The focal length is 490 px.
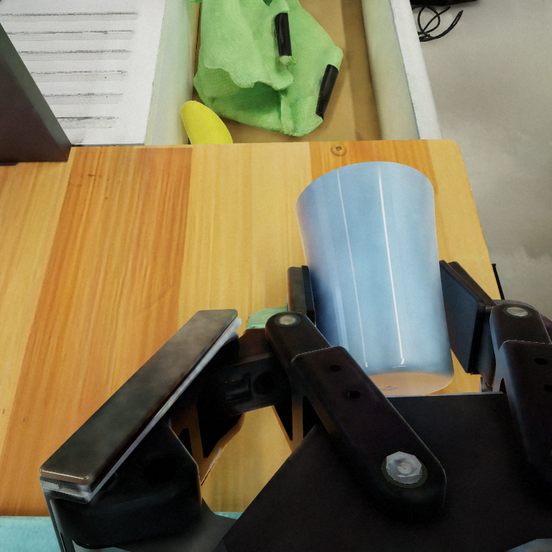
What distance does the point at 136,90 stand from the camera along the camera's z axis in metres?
0.274

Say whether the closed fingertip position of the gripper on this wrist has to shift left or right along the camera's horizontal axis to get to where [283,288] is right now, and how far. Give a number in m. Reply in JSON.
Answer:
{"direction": "left", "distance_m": 0.030}

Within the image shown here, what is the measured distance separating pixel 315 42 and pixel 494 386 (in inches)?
14.91

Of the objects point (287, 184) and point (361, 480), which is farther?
point (287, 184)

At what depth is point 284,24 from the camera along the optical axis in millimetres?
397

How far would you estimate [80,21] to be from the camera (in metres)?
0.305

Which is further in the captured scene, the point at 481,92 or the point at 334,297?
the point at 481,92

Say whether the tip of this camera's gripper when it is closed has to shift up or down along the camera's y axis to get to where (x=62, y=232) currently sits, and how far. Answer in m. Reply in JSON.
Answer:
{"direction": "up", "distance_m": 0.023}

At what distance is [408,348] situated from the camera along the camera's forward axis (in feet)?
0.440

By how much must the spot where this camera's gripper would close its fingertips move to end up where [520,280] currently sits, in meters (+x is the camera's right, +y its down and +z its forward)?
(0.392, 0.005, 0.689)

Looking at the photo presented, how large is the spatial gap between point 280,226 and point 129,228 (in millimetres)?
70

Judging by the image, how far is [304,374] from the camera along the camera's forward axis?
98 millimetres

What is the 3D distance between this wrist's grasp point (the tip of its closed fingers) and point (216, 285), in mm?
71

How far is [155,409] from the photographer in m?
0.090

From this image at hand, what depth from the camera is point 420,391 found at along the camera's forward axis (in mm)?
154

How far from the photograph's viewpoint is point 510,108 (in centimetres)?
106.5

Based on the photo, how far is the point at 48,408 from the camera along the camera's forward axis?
0.616 ft

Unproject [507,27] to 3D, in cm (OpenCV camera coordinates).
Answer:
(56.2, -60.2, 119.9)

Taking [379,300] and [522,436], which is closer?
[522,436]

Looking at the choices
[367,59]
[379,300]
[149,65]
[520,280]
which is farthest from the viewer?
[520,280]

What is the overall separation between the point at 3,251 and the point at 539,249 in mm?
898

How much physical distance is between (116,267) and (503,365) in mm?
166

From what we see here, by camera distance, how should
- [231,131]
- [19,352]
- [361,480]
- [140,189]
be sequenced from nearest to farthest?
[361,480], [19,352], [140,189], [231,131]

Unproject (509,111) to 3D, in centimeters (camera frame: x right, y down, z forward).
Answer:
(50.1, -35.4, 106.2)

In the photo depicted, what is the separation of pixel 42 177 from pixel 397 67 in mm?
223

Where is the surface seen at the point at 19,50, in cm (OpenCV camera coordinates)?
(-15.1, -13.3, 29.1)

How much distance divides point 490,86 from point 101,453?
122.4cm
